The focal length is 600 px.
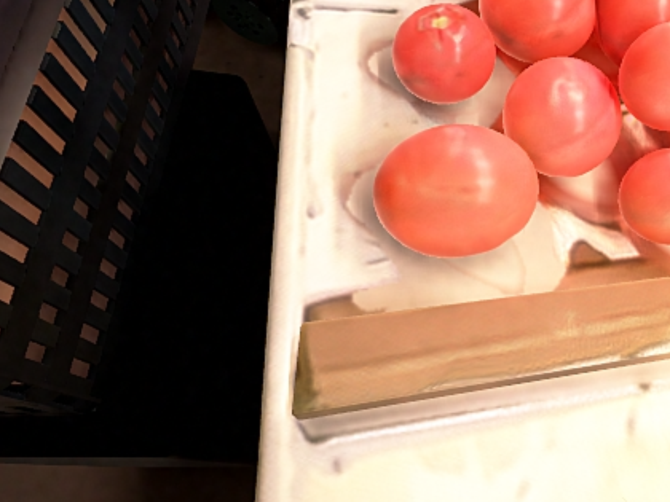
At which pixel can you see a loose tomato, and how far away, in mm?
(484, 200), 299 mm

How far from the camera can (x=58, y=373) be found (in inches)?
20.96

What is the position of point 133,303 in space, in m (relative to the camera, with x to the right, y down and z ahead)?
(-0.141, 0.042, 0.624)

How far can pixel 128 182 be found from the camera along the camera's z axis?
0.63m

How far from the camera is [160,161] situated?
0.66 m

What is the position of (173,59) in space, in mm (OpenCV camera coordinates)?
(-126, -189, 674)

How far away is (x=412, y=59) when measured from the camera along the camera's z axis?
0.36m

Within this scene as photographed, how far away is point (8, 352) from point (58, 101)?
6.64 inches

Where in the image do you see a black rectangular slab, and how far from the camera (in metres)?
(195, 227), 0.644 metres

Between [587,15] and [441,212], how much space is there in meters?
0.18

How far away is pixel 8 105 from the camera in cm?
45.8

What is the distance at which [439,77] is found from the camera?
0.36 metres

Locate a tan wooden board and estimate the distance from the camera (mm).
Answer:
[519,352], 311 mm

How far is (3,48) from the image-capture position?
0.43 meters

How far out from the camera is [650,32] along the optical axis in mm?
296
